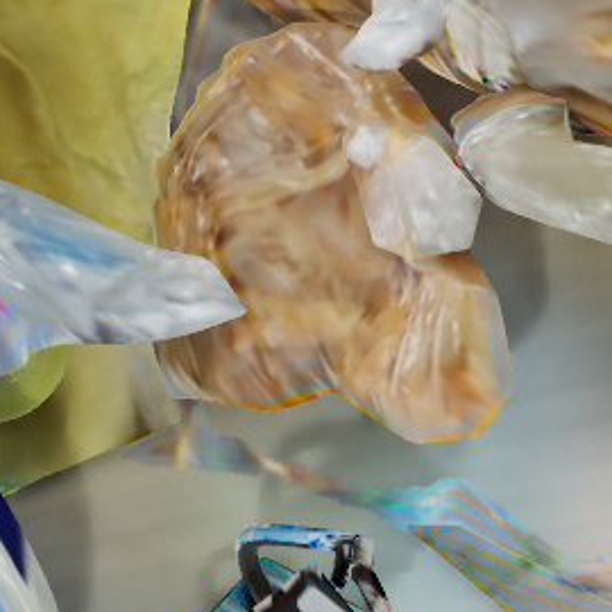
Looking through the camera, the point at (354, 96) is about 2.46 meters away.
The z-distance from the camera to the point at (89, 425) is 2.52 meters.
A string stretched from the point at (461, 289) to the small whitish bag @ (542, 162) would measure 0.07 meters.
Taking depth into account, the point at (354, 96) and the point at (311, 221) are 0.06 meters apart.
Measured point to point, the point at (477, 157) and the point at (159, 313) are 0.20 meters apart.
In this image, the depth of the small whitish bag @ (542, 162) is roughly 2.41 meters.
